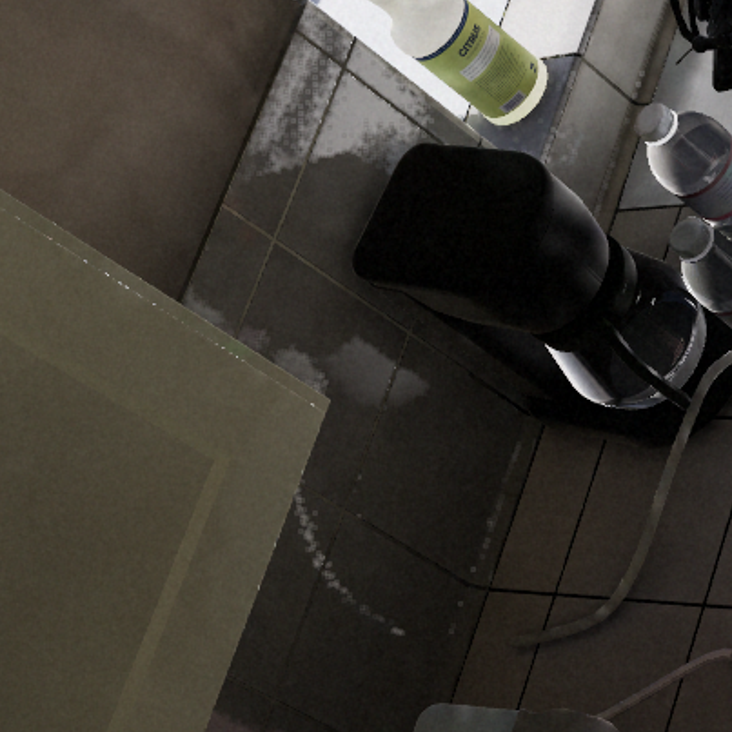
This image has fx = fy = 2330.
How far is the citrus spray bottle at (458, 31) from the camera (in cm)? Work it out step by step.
Real span ≈ 6.7 cm
Opposite edges: (427, 70), (477, 9)
Span in pixels = √((477 - 427)² + (70 - 9)²) = 79 px
Distance = focal length · real span / span in pixels = 2330 · 6.7 / 79 = 197.6 cm
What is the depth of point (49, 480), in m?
1.23
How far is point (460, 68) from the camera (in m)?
1.97
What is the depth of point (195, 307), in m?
1.70
